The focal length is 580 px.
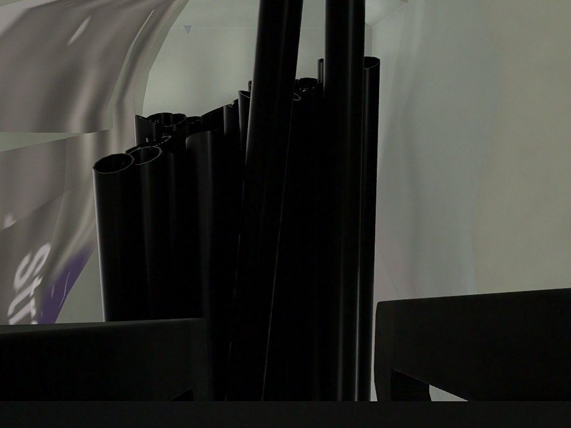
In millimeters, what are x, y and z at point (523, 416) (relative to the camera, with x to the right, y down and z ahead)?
(8, 7, 20)

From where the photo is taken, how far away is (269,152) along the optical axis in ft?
0.384

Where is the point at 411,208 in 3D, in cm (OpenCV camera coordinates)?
(3.4, -0.1, 15.5)

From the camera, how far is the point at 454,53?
0.339 ft

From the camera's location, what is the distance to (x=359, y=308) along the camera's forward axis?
13.9 centimetres

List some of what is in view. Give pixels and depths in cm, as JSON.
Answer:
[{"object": "black straw", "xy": [284, 14], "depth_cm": 11.1}]

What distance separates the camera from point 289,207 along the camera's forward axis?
135 millimetres

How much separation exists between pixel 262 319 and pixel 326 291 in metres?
0.017

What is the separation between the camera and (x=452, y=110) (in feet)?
0.366

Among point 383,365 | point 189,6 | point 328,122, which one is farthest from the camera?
point 189,6

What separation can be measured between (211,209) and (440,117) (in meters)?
0.055

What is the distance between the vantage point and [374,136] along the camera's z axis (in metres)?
0.133

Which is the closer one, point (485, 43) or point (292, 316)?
point (485, 43)

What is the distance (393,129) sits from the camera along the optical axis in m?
0.140

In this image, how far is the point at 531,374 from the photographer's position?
4.1 cm

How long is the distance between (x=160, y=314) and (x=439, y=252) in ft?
0.245

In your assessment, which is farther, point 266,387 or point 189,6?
point 189,6

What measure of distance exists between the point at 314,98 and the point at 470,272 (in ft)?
0.181
